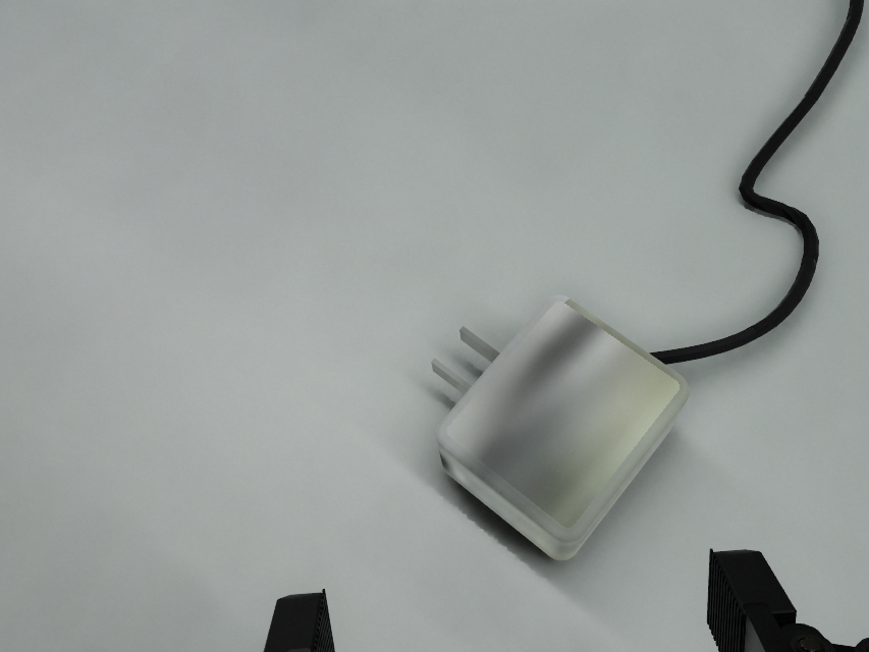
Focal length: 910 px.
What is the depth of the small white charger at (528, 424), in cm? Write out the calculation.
Real span: about 5.7 cm
Endpoints: (474, 495), (606, 324)
Span in pixels = sqrt((606 - 474)^2 + (495 - 324)^2) = 216 px
Depth = focal length * real span / span in pixels = 910 * 5.7 / 216 = 24.0 cm
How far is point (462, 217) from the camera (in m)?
0.294
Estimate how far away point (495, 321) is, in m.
0.278
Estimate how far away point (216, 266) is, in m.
0.292
